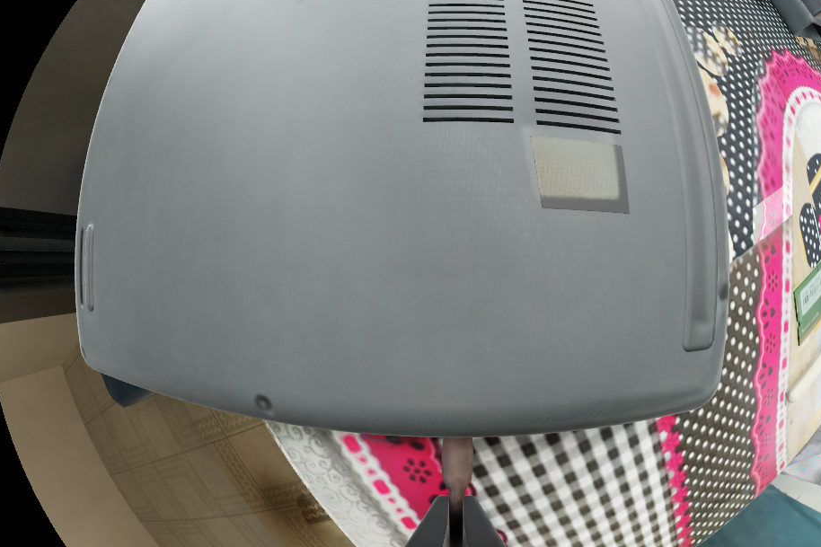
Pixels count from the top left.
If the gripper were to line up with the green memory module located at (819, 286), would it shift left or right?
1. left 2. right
2. right
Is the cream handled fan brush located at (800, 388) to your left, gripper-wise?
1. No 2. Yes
1. No
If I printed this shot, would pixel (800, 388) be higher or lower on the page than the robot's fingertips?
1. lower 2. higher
2. higher
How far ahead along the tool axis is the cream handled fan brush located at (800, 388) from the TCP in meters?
0.017 m
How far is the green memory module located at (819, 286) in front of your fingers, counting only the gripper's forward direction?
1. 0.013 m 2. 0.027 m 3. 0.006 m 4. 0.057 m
2. 0.027 m
